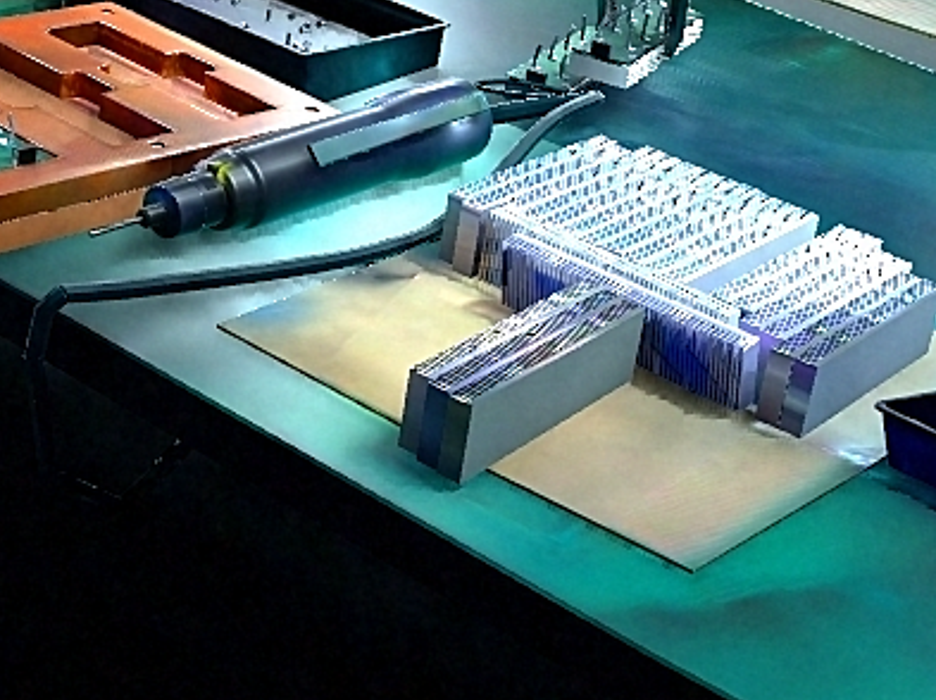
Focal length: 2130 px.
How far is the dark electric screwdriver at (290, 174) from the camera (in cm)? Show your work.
Actual size ≈ 4.9 cm
Opposite edges: (277, 131), (301, 211)
Apparent size = √((301 − 277)² + (211 − 131)²) = 84 px
Distance from the camera = focal length × actual size ÷ apparent size = 2130 × 4.9 ÷ 84 = 124.2 cm
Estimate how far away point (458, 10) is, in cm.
170.4
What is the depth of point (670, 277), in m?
1.20
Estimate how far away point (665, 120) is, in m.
1.57
